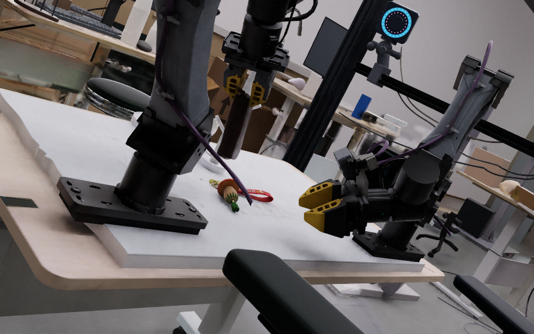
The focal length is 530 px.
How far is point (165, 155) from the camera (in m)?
0.680
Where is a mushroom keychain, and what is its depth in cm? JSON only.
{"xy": [229, 193], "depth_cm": 91.8}
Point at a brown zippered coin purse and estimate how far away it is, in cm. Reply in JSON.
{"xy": [242, 109], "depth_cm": 82.5}
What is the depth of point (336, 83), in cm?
222.0
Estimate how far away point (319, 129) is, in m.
2.288
